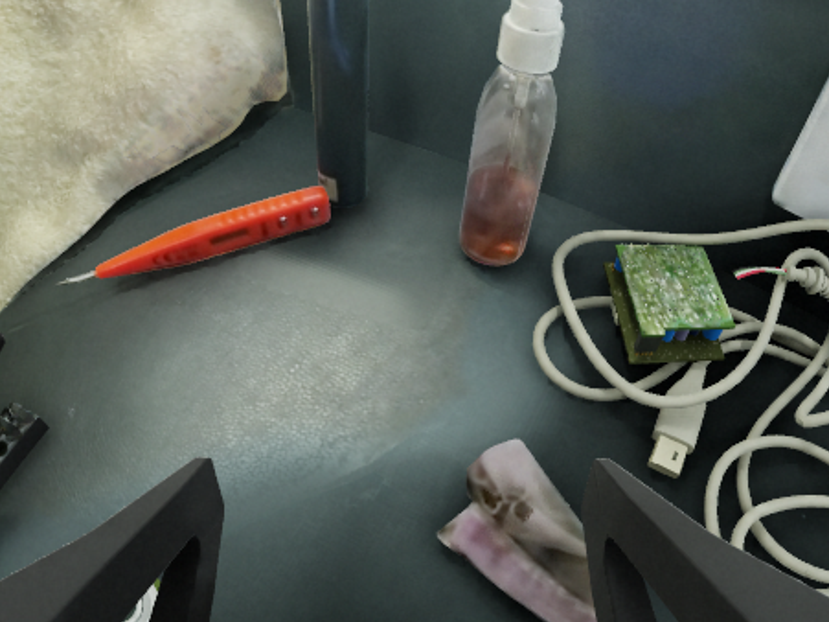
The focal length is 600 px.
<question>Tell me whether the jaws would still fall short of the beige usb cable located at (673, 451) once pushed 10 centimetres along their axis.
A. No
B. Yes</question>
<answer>A.</answer>
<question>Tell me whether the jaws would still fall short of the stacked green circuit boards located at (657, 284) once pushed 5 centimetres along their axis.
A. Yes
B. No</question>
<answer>A.</answer>
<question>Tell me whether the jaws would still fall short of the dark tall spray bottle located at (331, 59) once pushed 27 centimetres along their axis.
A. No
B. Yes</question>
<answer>A.</answer>
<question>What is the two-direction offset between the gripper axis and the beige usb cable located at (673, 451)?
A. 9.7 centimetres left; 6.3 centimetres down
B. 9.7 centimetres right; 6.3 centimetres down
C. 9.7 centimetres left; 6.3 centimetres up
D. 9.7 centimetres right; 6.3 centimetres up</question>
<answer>B.</answer>
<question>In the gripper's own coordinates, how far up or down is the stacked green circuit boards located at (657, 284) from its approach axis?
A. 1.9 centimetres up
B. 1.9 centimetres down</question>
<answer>B.</answer>
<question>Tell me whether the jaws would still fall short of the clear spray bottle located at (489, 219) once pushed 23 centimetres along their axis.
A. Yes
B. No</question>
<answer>B.</answer>
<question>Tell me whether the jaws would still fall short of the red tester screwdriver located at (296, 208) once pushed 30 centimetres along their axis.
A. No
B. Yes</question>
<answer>A.</answer>
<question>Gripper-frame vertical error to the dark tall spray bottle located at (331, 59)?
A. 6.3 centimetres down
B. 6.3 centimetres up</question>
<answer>B.</answer>
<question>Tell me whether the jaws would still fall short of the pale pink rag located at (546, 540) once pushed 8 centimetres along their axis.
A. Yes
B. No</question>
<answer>B.</answer>
